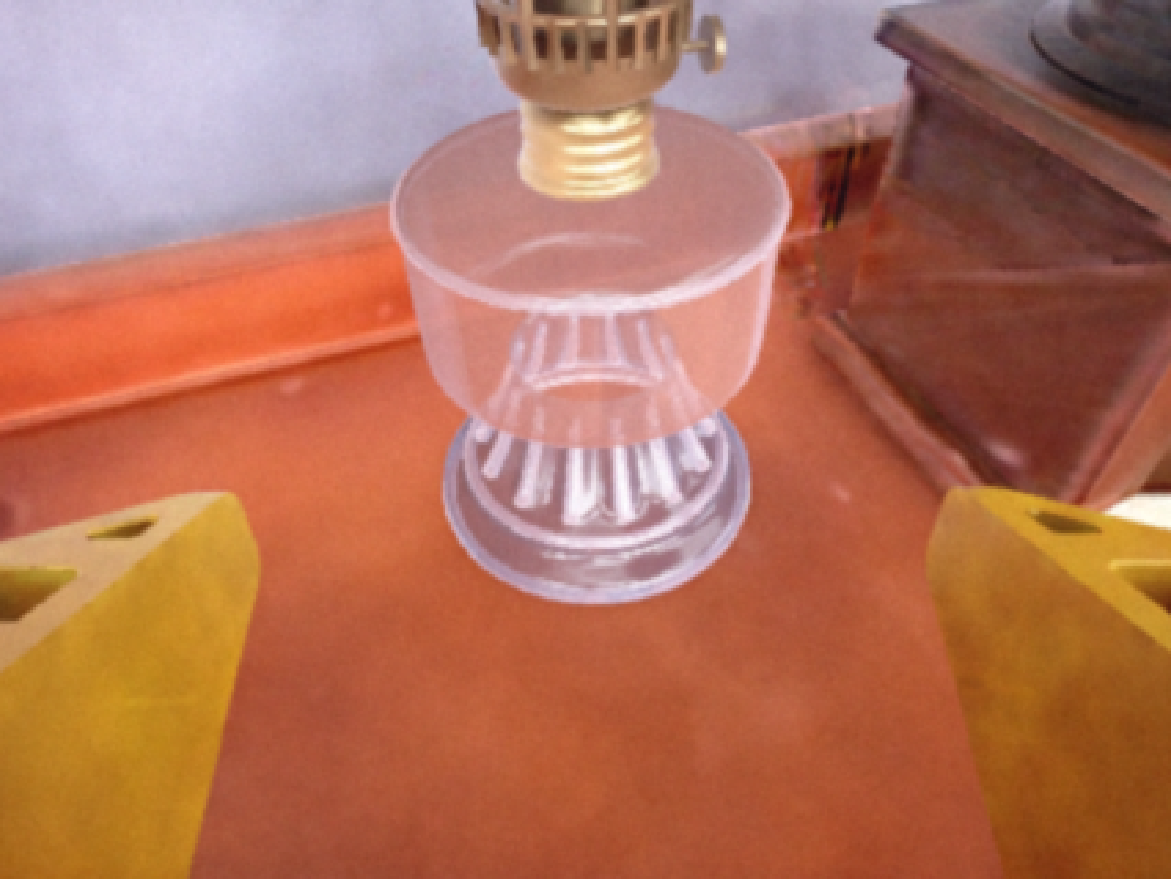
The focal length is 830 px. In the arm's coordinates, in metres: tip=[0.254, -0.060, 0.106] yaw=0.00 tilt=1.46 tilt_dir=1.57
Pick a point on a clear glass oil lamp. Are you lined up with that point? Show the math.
Clear glass oil lamp: pixel (633, 361)
Spot straight below the gripper: (597, 759)
Error right in the image ≈ 0.008 m
Error up in the image ≈ 0.035 m
Image right, in the arm's axes = (cos(yaw), sin(yaw)) = (cos(0.00), sin(0.00)) = (1.000, 0.000)
Image up, in the arm's axes = (-sin(yaw), cos(yaw)) = (0.000, 1.000)
Move = error right × image right + error up × image up = 0.008 × (1.000, 0.000) + 0.035 × (0.000, 1.000) = (0.008, 0.035) m
Target = tip + move = (0.254, -0.060) + (0.008, 0.035) = (0.262, -0.025) m
Length of the move = √(0.008² + 0.035²) = 0.036 m
Lined up (within 0.02 m)? 0.036 ≥ 0.02, so no
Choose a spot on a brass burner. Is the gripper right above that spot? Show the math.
Brass burner: pixel (584, 48)
Spot straight below the gripper: (597, 759)
Error right in the image ≈ 0.001 m
Error up in the image ≈ 0.052 m
Image right, in the arm's axes = (cos(yaw), sin(yaw)) = (cos(0.00), sin(0.00)) = (1.000, 0.000)
Image up, in the arm's axes = (-sin(yaw), cos(yaw)) = (0.000, 1.000)
Move = error right × image right + error up × image up = 0.001 × (1.000, 0.000) + 0.052 × (0.000, 1.000) = (0.001, 0.052) m
Target = tip + move = (0.254, -0.060) + (0.001, 0.052) = (0.255, -0.008) m
Length of the move = √(0.001² + 0.052²) = 0.052 m
Lined up (within 0.02 m)? 0.052 ≥ 0.02, so no
